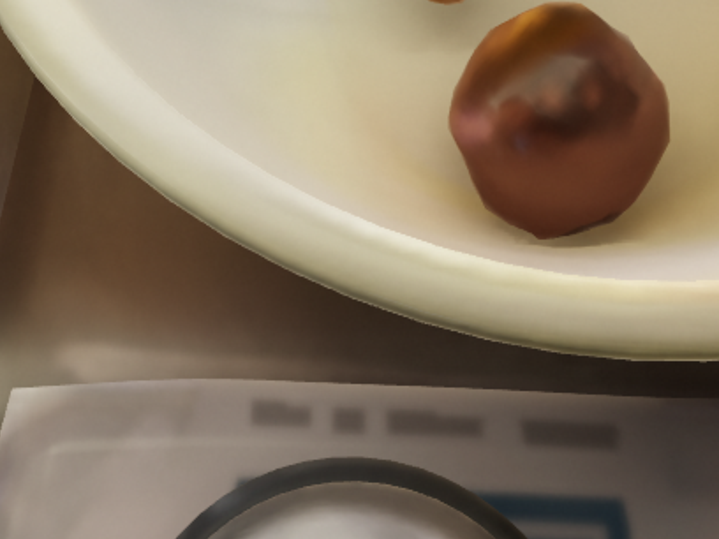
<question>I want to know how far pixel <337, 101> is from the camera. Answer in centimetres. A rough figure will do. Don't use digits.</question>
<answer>twenty-two centimetres</answer>
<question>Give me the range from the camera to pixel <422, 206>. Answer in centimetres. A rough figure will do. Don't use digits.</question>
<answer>twenty centimetres</answer>
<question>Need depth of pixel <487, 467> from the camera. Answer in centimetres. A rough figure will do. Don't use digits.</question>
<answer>fifteen centimetres</answer>
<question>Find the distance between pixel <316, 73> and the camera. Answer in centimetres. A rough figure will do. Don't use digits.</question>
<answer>twenty-two centimetres</answer>
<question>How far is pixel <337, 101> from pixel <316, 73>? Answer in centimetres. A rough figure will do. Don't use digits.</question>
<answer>one centimetre</answer>
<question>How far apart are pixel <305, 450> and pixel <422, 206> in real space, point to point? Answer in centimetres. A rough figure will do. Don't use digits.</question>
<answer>eight centimetres</answer>
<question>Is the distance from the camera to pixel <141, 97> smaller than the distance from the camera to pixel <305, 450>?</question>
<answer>yep</answer>
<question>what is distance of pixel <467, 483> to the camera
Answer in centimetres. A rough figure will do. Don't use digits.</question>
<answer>fifteen centimetres</answer>
